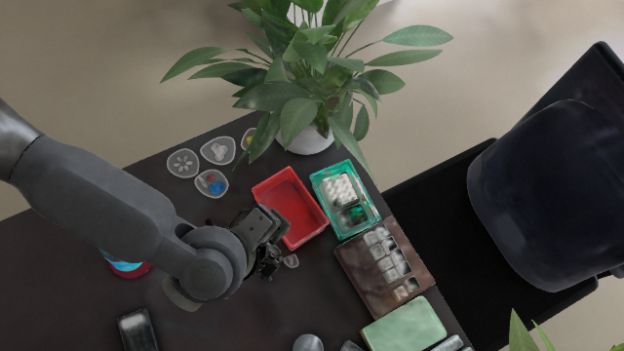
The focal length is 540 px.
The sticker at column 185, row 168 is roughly 2.6 in across.
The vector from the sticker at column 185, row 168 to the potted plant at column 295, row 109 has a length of 15.3 in.
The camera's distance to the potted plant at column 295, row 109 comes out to 32.4 in.
